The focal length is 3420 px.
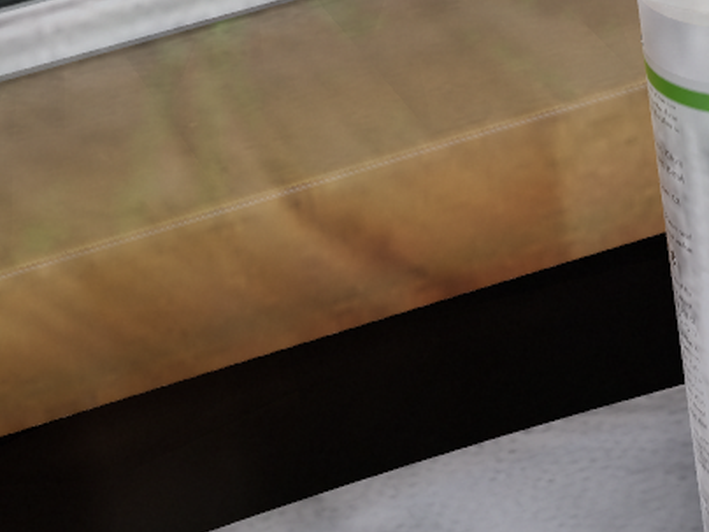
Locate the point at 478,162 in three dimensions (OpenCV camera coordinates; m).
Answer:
(0.021, -0.018, 0.584)

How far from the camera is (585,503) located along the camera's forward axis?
1.410 ft

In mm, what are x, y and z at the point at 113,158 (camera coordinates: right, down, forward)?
(-42, -18, 593)

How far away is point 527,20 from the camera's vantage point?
2.020 feet

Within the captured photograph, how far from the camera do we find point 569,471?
1.432 ft

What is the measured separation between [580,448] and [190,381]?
0.163 metres

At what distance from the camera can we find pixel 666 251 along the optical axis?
24.16 inches

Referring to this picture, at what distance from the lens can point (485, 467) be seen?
0.440 metres

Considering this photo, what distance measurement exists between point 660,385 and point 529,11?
72mm

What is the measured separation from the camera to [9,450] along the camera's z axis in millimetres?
587

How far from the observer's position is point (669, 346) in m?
0.623

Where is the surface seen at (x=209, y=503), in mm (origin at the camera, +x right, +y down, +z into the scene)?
(-26, 42, 605)

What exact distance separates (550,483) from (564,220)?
16.4cm

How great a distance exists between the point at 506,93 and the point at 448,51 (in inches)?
0.85

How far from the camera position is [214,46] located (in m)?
0.625

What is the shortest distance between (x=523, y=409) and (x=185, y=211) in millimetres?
83

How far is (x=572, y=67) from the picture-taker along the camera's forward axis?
1.957 ft

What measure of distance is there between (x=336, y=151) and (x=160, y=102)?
0.138ft
